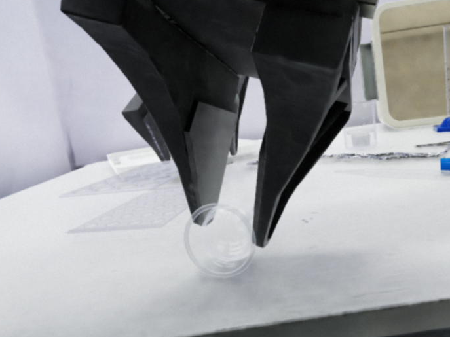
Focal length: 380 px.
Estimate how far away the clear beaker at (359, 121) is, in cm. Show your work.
Real size ≈ 6.2 cm
Edges: (359, 101), (360, 149)
Size in the image = sqrt((360 - 359)^2 + (149 - 101)^2) = 48 px
Depth = focal length * real size / size in the image = 380 * 6.2 / 48 = 49.1 cm
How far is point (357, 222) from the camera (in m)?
0.224
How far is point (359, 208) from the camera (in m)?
0.251
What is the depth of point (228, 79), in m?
0.180
